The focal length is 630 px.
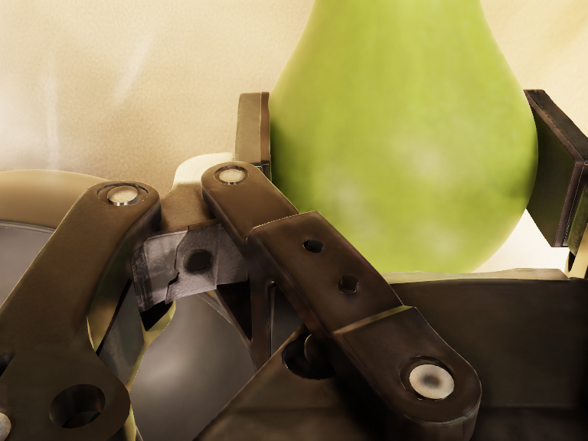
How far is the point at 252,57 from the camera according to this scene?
0.209 metres

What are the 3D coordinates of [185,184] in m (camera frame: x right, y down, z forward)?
(-0.021, -0.007, 0.120)

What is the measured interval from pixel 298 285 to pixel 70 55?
0.157m

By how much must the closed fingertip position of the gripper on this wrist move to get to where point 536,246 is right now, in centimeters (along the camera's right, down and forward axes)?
(7.9, 3.7, 10.1)

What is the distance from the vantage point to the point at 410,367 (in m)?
0.071

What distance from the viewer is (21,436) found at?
0.223 feet

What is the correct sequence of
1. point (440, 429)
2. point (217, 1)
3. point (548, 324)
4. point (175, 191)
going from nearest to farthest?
point (440, 429) < point (548, 324) < point (175, 191) < point (217, 1)

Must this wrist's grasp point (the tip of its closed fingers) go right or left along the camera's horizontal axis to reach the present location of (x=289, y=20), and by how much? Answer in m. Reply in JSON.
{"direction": "left", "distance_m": 0.025}

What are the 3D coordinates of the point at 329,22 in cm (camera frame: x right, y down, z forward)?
(0.7, -4.2, 13.2)

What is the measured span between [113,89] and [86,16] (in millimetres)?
25

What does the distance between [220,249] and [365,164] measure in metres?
0.033

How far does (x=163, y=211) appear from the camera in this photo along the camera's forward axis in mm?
112

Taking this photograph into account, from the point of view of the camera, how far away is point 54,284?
0.087 m

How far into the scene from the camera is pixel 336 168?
0.405ft

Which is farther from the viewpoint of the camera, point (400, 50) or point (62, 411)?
point (400, 50)

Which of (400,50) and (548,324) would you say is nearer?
(548,324)

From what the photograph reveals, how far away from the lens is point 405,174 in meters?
0.120

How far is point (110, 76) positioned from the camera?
210 mm

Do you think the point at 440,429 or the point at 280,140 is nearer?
the point at 440,429

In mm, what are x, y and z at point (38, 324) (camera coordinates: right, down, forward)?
(-33, 14, 82)

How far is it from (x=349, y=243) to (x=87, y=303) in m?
0.037

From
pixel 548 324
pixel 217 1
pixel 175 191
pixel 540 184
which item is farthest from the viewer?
pixel 217 1

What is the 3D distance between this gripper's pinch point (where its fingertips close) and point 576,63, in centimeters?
9.5

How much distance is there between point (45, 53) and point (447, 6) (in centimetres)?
13.7

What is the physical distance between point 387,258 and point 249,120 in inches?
1.67

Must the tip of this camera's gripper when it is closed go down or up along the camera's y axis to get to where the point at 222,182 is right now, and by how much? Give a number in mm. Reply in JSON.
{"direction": "down", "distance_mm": 19}

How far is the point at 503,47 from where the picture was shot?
0.691ft
